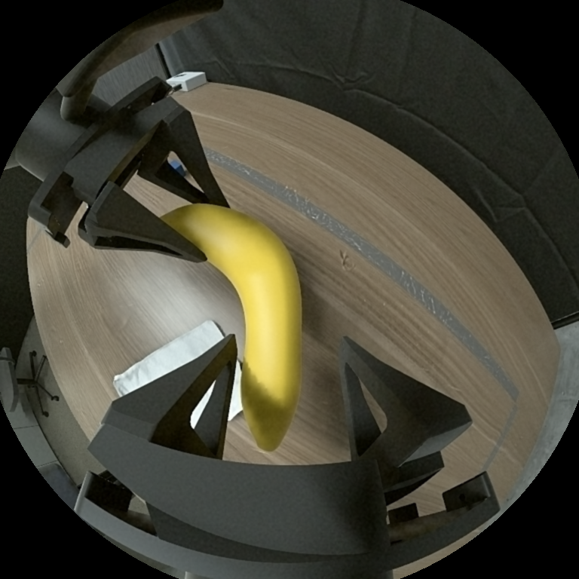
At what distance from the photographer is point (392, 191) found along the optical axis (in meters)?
0.281

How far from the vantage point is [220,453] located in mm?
75

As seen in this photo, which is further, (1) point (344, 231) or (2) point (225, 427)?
(1) point (344, 231)

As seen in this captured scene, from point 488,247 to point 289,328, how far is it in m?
0.414

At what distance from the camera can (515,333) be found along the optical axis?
0.222m

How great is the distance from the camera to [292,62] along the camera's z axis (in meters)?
0.276

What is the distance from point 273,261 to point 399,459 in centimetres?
10.1

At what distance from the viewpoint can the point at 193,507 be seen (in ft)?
0.077

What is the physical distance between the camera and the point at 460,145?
0.236 metres

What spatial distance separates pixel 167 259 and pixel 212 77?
2.135 ft

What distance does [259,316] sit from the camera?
99mm

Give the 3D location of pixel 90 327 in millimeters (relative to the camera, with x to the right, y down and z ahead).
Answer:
(-282, 54, 205)

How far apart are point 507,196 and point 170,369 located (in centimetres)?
61.1

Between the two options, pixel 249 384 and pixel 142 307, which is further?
pixel 142 307

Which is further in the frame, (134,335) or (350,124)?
(350,124)

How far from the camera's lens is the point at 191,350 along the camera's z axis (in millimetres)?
206

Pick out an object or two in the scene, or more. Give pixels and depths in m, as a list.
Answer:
- yellow toy banana (275, 280): 0.104 m
- white box (194, 78): 0.367 m

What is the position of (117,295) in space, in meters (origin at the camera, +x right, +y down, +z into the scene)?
(-0.230, 0.009, 0.220)
